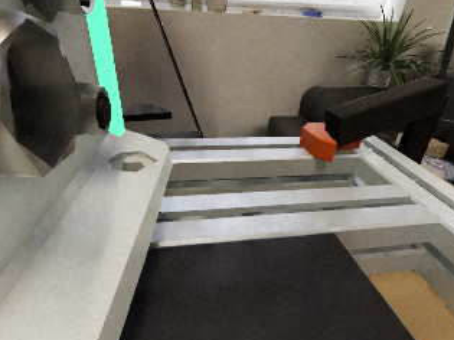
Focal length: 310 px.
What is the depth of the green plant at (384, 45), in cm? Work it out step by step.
Real size: about 31.6 cm
Opposite edges: (384, 11), (386, 86)
Size in the image = sqrt((386 - 384)^2 + (86 - 11)^2) = 75 px
Depth = focal length * real size / size in the image = 310 * 31.6 / 75 = 130.6 cm
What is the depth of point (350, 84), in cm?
162.5
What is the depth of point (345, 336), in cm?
8.9
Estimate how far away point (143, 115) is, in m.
0.988
